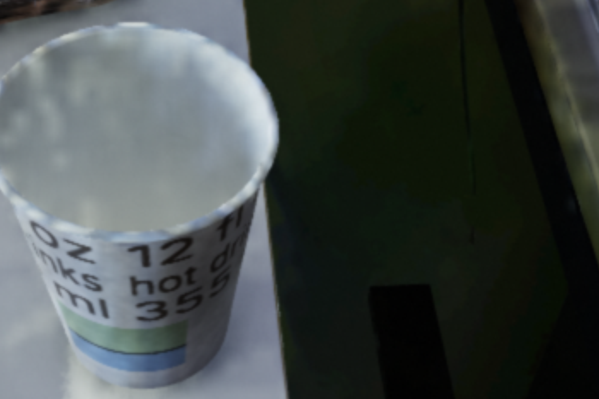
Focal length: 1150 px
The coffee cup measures 8 centimeters across.
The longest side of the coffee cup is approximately 12 centimeters.
